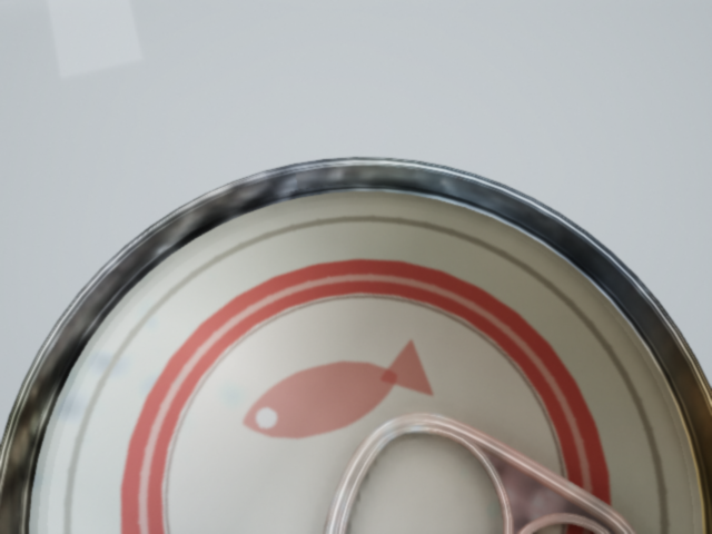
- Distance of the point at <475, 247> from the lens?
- about 0.095m
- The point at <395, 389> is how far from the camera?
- about 0.088m
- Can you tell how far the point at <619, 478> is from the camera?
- about 0.084m
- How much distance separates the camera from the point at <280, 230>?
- about 0.097m
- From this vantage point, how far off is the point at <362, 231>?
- about 0.096m
